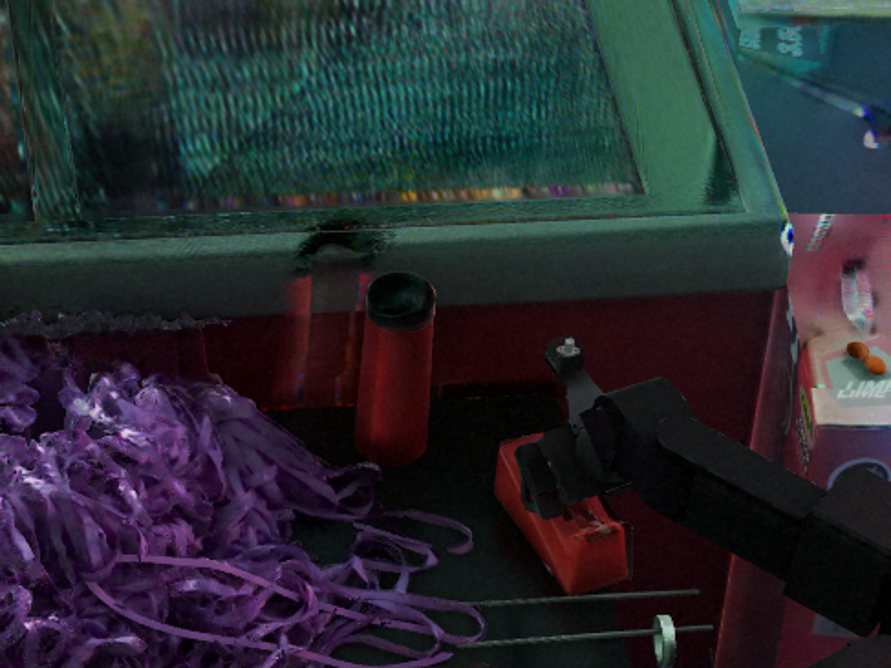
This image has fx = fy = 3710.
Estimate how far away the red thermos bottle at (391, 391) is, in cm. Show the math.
True size ≈ 6.3 cm
Edges: (358, 389), (429, 394)
Apparent size = √((429 − 358)² + (394 − 389)²) = 71 px
Distance = focal length × true size / apparent size = 3710 × 6.3 / 71 = 329.2 cm
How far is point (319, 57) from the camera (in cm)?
351.8
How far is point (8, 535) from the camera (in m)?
3.072
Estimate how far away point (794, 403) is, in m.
3.394
